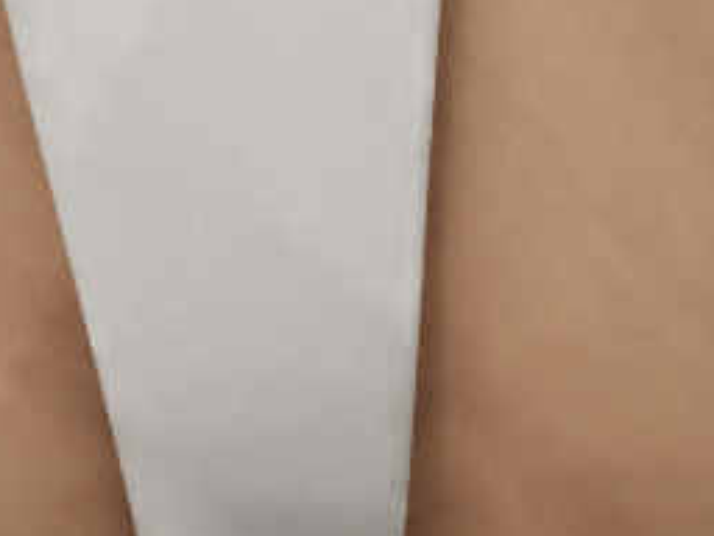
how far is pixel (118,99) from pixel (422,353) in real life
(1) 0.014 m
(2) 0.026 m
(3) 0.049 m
(2) 0.026 m
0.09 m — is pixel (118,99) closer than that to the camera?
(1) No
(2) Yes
(1) No
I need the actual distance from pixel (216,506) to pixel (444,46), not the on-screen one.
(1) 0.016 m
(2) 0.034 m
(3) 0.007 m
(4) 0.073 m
(2) 0.034 m
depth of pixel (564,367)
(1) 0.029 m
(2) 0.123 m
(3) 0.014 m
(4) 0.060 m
(2) 0.123 m
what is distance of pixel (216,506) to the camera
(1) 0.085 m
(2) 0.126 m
(2) 0.126 m
